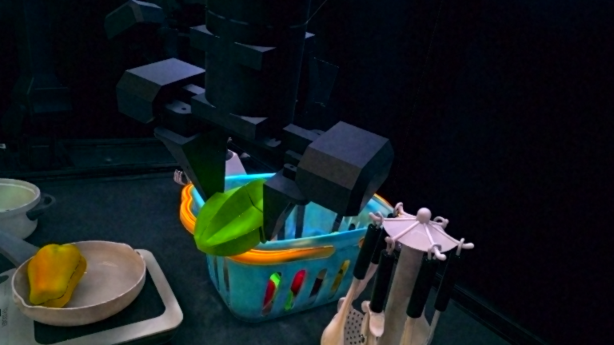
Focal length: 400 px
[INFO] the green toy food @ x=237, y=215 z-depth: 28.0 cm
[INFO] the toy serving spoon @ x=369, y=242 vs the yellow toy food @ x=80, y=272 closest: The toy serving spoon
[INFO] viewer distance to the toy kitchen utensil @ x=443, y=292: 32.1 cm
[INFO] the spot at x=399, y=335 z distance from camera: 34.5 cm
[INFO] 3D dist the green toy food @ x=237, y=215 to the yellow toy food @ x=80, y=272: 23.2 cm
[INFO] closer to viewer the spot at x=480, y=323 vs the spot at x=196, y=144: The spot at x=196, y=144
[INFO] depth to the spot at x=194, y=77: 28.0 cm
